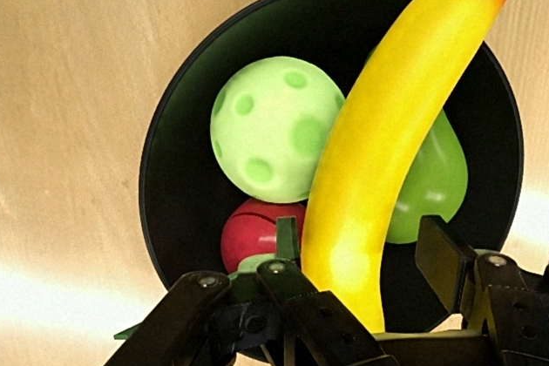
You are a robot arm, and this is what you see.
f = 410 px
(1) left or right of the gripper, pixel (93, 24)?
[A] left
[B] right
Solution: [A] left
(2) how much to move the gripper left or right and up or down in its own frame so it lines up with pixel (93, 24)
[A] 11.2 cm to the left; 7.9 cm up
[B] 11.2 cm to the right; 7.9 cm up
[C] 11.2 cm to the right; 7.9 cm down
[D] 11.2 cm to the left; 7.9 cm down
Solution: [A] 11.2 cm to the left; 7.9 cm up
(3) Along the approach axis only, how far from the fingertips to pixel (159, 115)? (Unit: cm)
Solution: 1.3 cm.
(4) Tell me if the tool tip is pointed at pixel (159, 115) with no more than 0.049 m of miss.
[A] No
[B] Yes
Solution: [A] No
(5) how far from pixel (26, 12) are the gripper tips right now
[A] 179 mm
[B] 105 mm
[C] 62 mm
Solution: [A] 179 mm
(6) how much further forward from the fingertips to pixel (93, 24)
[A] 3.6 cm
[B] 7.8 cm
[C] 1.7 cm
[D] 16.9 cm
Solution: [B] 7.8 cm
